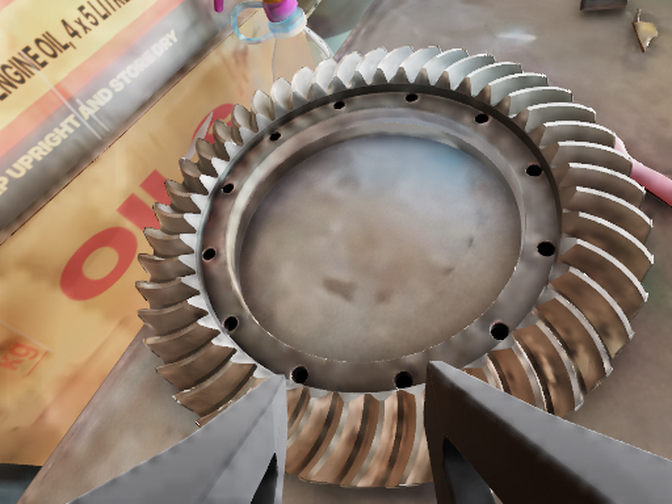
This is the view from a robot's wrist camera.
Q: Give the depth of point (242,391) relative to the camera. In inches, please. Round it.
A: 8 inches.
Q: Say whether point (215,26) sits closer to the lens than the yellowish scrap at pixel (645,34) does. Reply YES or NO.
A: NO.
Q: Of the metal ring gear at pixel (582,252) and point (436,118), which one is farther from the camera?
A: Point (436,118).
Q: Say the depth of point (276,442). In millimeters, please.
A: 70 millimeters.
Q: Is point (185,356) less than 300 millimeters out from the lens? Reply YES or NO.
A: YES.
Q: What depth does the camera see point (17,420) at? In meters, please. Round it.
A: 0.46 meters.
